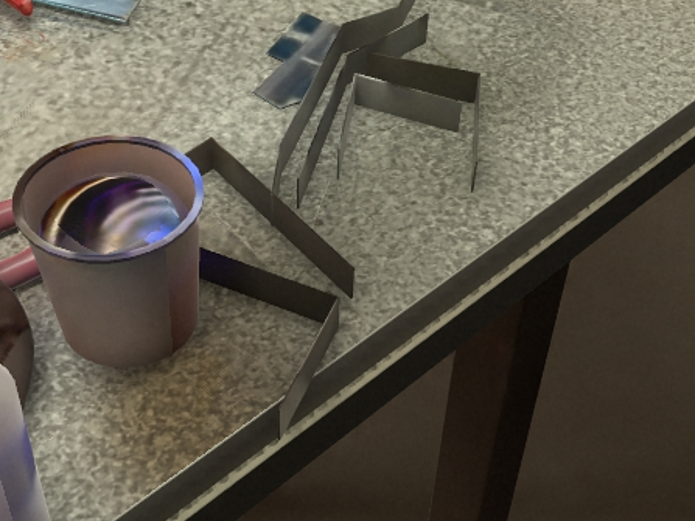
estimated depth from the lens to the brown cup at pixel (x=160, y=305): 0.54 m
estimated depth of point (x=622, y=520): 1.63 m
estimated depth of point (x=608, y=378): 1.81 m
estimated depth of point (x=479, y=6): 0.81 m
